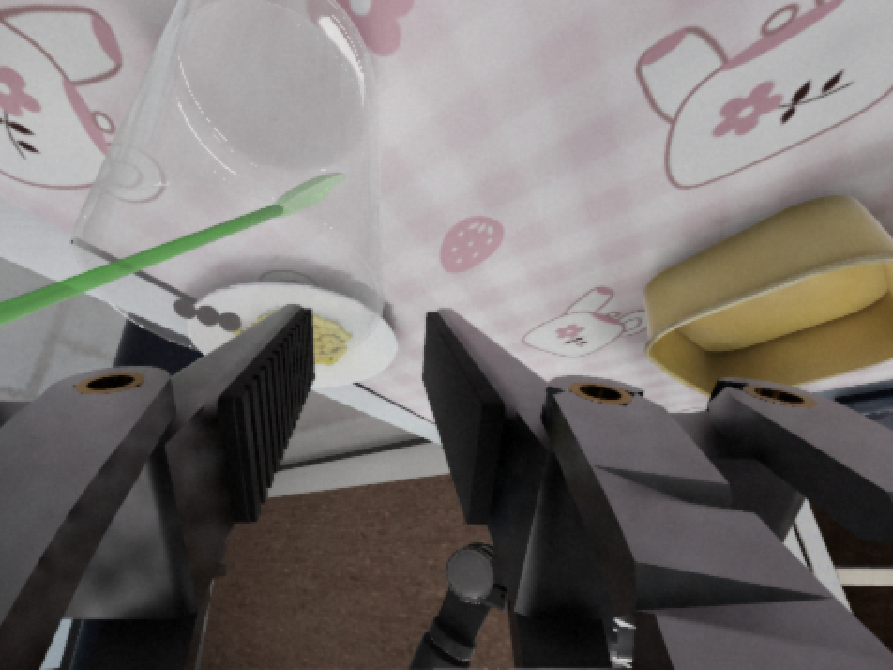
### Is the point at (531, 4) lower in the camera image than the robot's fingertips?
No.

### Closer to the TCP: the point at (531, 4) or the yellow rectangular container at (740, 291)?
The point at (531, 4).

